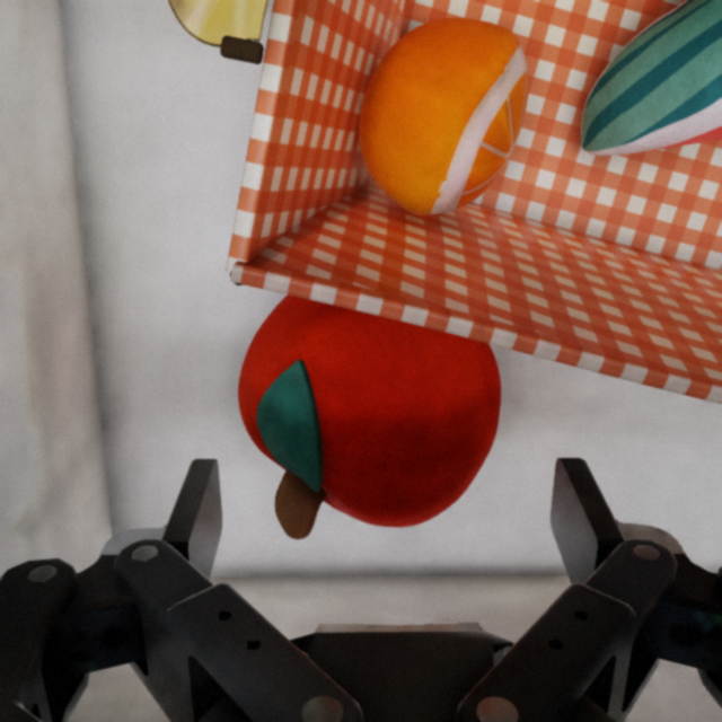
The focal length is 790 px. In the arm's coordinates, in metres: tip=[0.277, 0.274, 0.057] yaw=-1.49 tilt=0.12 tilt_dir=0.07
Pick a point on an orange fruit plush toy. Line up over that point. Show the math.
Orange fruit plush toy: pixel (439, 142)
Spot straight below the gripper: (379, 384)
Offset right in the picture ≈ 0.013 m
Offset up in the picture ≈ 0.085 m
Picture right, in the arm's axes = (cos(yaw), sin(yaw)) = (cos(-1.49), sin(-1.49)) = (0.081, -0.997)
Picture up, in the arm's axes = (-sin(yaw), cos(yaw)) = (0.997, 0.081)
Move = offset right × picture right + offset up × picture up = 0.013 × (0.081, -0.997) + 0.085 × (0.997, 0.081) = (0.086, -0.006) m
Target = tip + move = (0.277, 0.274) + (0.086, -0.006) = (0.363, 0.268) m
Length of the move = √(0.086² + (-0.006)²) = 0.086 m
Already lined up (within 0.02 m)? 0.086 ≥ 0.02, so no
